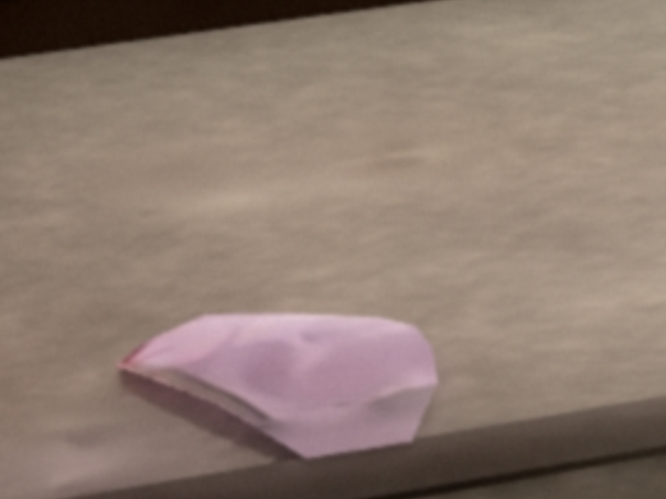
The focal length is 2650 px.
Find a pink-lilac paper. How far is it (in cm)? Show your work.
Location: (384, 396)
Edge pixels: (155, 379), (432, 392)
Apparent span = sqrt((432 - 155)**2 + (392 - 379)**2) = 277 px
Real span ~ 24.8 cm
Distance = focal length * real span / apparent span = 2650 * 24.8 / 277 = 237.3 cm
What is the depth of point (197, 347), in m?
2.40
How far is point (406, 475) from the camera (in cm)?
214.1
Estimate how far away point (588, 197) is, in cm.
281.2
